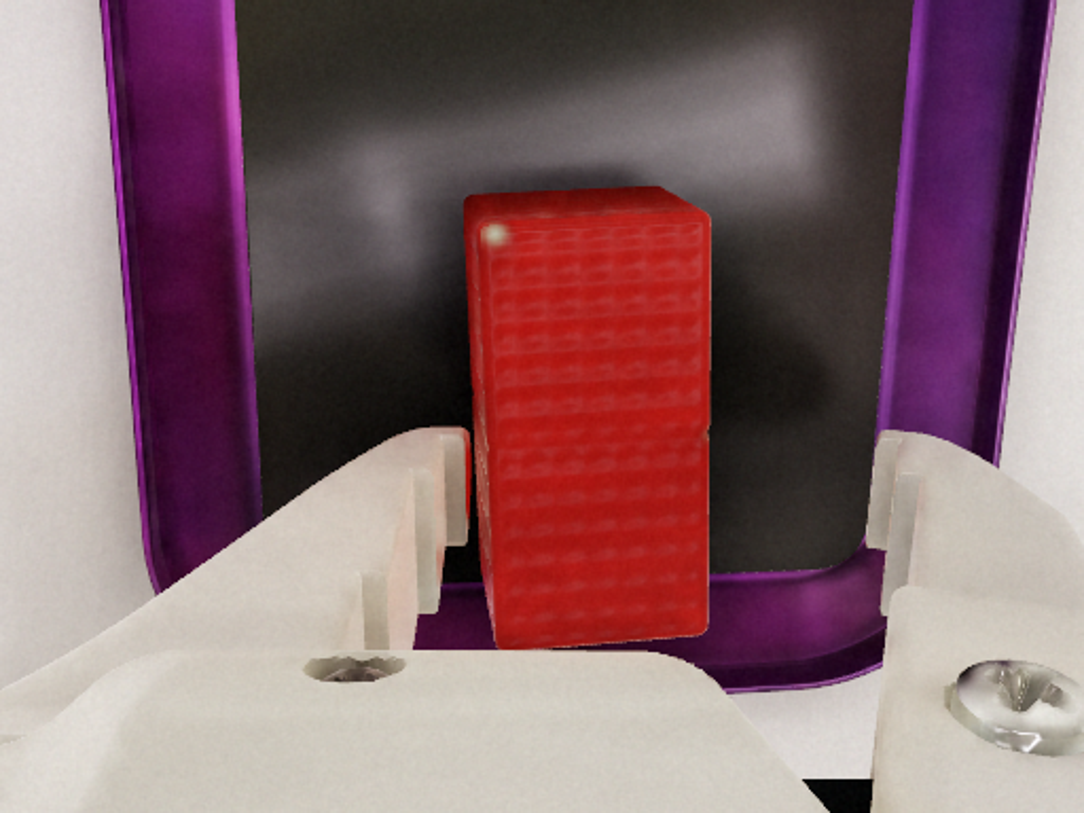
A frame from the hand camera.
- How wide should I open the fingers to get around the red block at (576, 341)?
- 2 centimeters
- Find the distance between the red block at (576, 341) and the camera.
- 11 centimeters
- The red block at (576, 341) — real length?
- 4 centimeters
